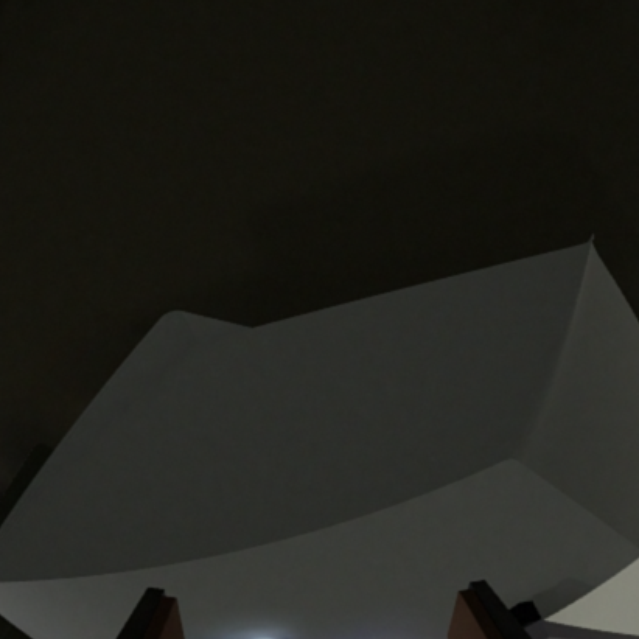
### Does the spot at pixel (538,549) or the spot at pixel (341,344) sit farther from the camera? Tell me briefly.
It would be the spot at pixel (341,344).

### The spot at pixel (319,417) to the spot at pixel (613,377), how far (centimeters)? Tell me briefly.
Just about 24.8 cm.

### For this image, determine the depth of the spot at pixel (319,417). I need it in centimeters. Tell me briefly.
Depth: 25.1 cm.

### Of the spot at pixel (618,377) and the spot at pixel (118,611), which has the smaller depth? Tell me briefly.
The spot at pixel (118,611) is in front.

### Need to know the nearer one: the spot at pixel (254,541) or the spot at pixel (613,377). Tell me briefly.
That would be the spot at pixel (254,541).

